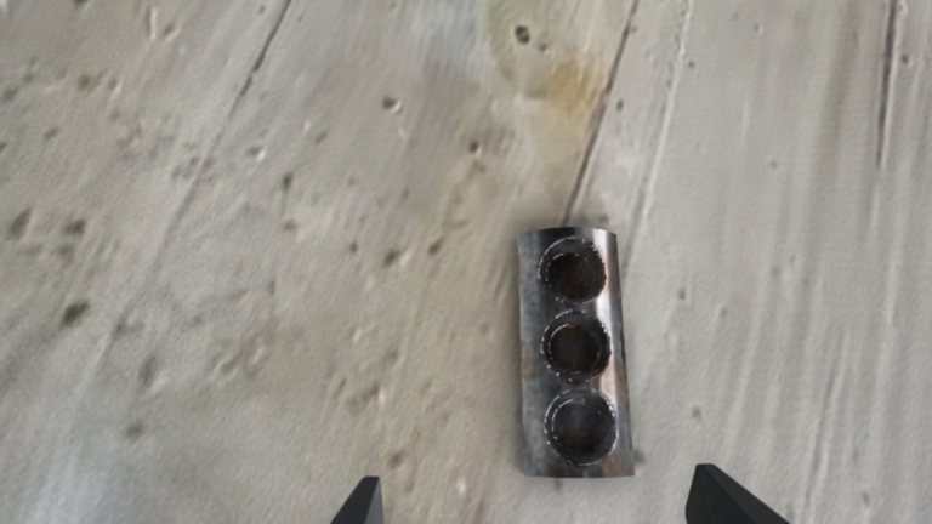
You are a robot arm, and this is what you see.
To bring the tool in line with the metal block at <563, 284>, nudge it right.
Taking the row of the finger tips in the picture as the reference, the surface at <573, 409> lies above it.
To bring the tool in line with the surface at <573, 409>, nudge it right.
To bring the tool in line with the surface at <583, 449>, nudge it right.
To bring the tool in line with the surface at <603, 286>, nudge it right.
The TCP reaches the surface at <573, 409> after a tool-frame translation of 1.9 cm right, 2.9 cm down and 5.5 cm forward.
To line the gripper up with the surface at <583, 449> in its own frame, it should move 2.1 cm right and 3.7 cm down.
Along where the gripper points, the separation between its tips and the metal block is 8.1 cm.
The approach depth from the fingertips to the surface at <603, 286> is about 7.6 cm.
